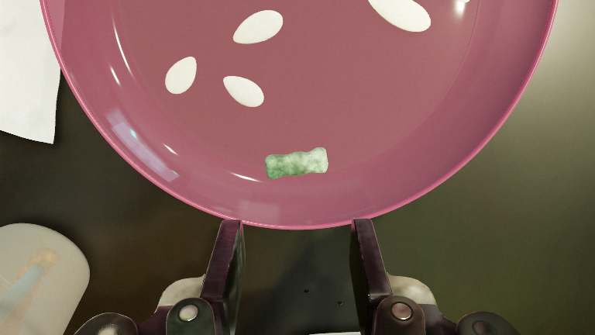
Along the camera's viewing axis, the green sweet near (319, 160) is 18 cm out.
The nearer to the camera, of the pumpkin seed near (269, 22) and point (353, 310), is the pumpkin seed near (269, 22).
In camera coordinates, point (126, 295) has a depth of 24 cm.
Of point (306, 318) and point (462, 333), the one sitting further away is point (306, 318).
